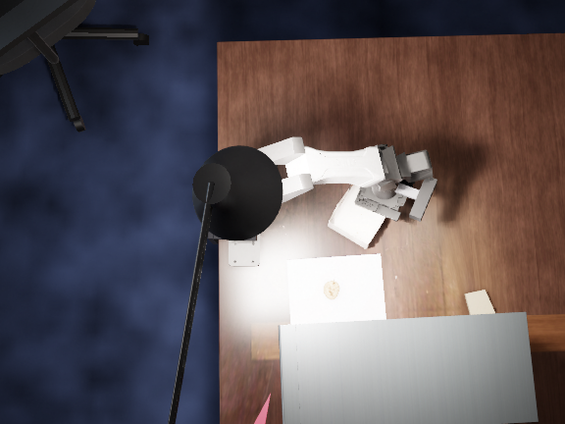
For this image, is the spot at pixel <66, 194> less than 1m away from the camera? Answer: No.
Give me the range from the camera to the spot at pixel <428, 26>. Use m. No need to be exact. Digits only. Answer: 2.4
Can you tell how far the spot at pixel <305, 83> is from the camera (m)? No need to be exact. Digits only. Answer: 1.6
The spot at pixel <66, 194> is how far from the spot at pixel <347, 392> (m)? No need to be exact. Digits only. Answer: 1.5
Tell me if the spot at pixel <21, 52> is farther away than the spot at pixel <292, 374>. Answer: Yes.
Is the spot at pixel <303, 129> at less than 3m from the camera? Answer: Yes.
